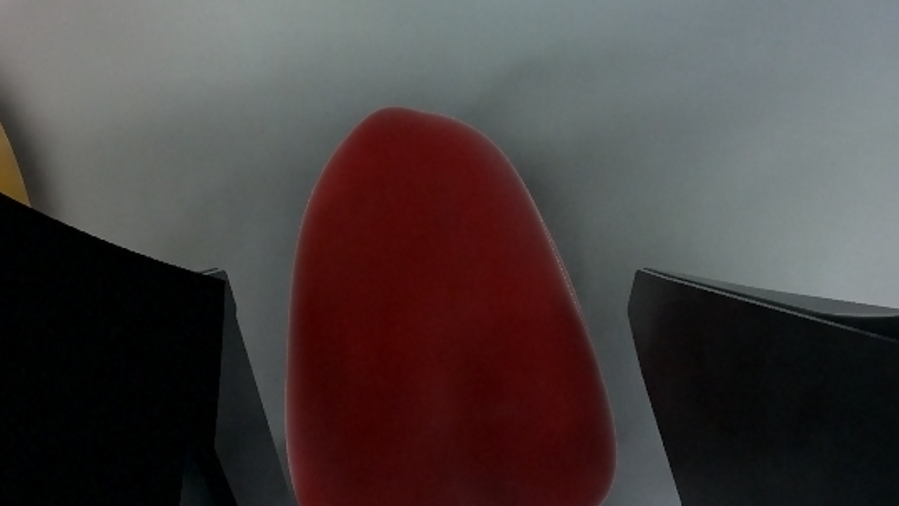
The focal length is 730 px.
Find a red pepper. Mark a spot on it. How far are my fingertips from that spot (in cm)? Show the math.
Where the fingertips would meet: pixel (431, 288), depth ≈ 13.5 cm
Red pepper: pixel (474, 384), depth ≈ 11.6 cm
Forward = object depth - fingertip depth = 11.6 - 13.5 = -1.9 cm
Right of the fingertips ≈ 0.7 cm
Down from the fingertips ≈ 1.3 cm
Straight-line distance = √(forward² + right² + down²) = √((-1.9)² + 0.7² + 1.3²) = 2.4 cm
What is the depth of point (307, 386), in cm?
12.5
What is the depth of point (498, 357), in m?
0.116
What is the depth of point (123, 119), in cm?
19.1
